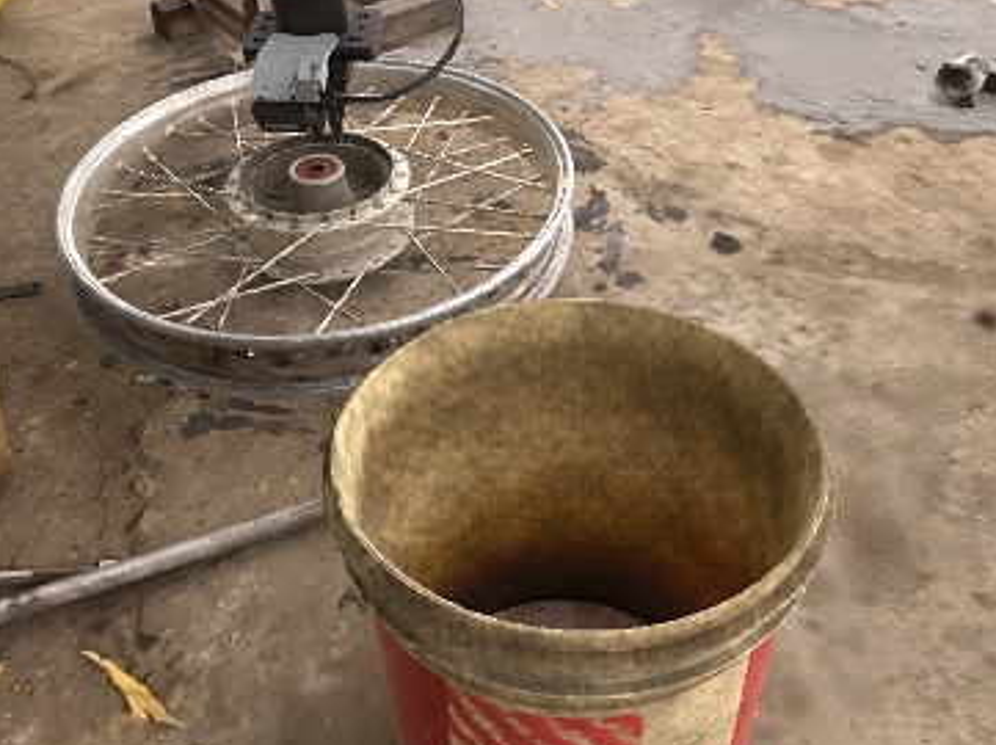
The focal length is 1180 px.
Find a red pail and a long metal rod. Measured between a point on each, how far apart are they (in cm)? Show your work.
Red pail: pixel (652, 558), depth ~ 67.2 cm
Long metal rod: pixel (282, 522), depth ~ 76.8 cm
Difference across the image ~ 22.6 cm
Depth difference = 76.8 - 67.2 = 9.6 cm
Distance = sqrt(difference across the image**2 + depth difference**2) = sqrt(22.6**2 + 9.6**2) = 24.6 cm
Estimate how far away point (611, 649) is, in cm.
43.8
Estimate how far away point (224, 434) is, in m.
0.855
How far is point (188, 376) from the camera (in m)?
0.857
